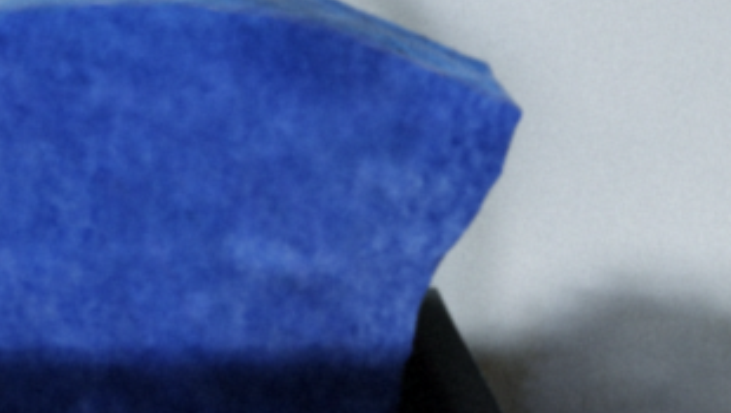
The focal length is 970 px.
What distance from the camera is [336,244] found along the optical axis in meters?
0.116

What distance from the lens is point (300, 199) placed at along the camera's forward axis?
0.113 meters

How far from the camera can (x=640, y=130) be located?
13.2 centimetres

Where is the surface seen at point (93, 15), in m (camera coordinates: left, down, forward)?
(0.029, -0.020, 0.099)

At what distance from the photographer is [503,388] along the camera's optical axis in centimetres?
15.4

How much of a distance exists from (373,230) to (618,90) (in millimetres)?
37

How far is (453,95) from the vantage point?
110mm

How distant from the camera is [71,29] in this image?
99mm

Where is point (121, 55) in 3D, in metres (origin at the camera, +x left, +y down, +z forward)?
(0.026, -0.016, 0.101)

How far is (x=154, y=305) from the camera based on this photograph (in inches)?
4.63

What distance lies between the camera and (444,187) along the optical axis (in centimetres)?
11.4

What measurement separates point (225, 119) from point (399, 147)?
0.020 meters

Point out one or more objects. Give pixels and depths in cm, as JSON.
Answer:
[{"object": "blue sponge", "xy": [145, 362], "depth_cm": 12.1}]
